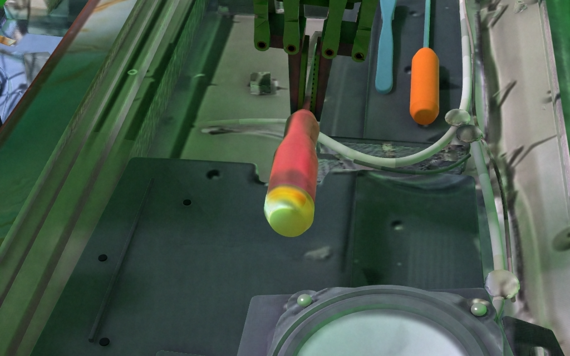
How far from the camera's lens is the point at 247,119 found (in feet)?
2.35

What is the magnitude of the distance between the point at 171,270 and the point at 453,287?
0.18m

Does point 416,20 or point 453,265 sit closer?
point 453,265

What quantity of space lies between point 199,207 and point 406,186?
0.15 m

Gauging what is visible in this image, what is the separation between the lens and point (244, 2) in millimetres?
867

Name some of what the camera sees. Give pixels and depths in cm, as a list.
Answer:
- orange screwdriver (428, 100): 67.0 cm
- red screwdriver (281, 203): 47.5 cm
- teal brush (387, 48): 75.1 cm

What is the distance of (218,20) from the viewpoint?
2.862 ft

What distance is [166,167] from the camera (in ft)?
2.07

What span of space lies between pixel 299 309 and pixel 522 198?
0.854ft

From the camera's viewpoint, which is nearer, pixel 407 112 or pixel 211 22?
pixel 407 112

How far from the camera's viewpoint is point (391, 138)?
669 millimetres

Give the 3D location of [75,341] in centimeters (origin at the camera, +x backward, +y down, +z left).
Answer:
(-50.4, 9.7, 12.4)

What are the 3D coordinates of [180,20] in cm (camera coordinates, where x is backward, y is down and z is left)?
(-80.6, -14.9, 9.9)

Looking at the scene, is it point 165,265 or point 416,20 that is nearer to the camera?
point 165,265

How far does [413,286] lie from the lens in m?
0.53

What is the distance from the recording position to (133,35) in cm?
78.7

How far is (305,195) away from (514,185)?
22.7 centimetres

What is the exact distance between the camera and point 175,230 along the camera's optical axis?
577mm
